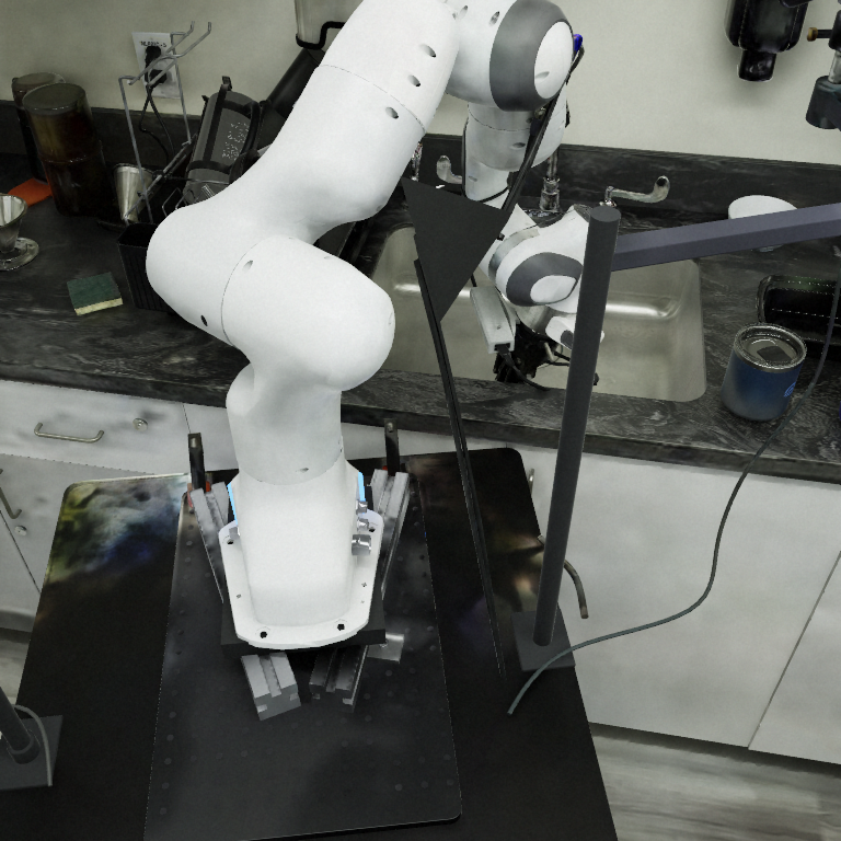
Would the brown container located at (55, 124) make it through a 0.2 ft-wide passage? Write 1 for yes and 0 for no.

0

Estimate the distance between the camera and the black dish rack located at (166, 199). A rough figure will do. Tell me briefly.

Approximately 5 ft.

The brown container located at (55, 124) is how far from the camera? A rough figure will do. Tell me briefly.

Roughly 5 ft.

